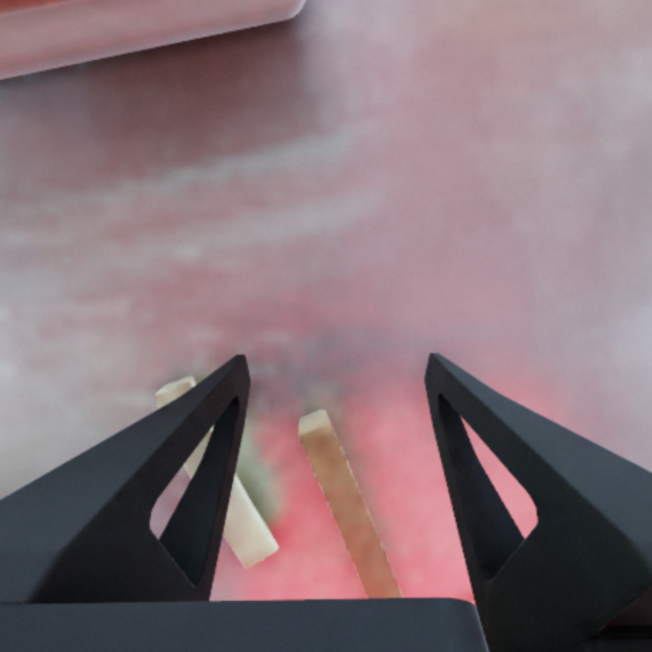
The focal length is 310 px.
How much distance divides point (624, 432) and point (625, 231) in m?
0.096

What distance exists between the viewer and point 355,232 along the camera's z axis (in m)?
0.136

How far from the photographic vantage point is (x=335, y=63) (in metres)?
0.130

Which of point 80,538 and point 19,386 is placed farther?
point 19,386

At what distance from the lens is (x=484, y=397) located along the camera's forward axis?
7.7 cm

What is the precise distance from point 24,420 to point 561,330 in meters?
0.244

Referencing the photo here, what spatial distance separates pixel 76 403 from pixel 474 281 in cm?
18.4

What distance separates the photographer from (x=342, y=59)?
0.425 ft

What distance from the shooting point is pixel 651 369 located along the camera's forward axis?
146 mm

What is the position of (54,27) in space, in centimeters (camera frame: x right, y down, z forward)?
(-7.9, -8.7, 9.2)

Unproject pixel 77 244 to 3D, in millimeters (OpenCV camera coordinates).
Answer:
(-104, -35, 134)

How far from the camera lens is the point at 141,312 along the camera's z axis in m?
0.137

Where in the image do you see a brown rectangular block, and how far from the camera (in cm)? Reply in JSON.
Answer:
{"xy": [349, 518], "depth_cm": 12.5}

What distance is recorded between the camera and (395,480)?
148 millimetres

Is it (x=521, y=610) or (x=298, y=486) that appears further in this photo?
(x=298, y=486)

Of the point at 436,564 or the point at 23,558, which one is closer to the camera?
the point at 23,558

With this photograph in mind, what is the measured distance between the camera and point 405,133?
0.133 metres

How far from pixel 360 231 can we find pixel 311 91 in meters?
0.061
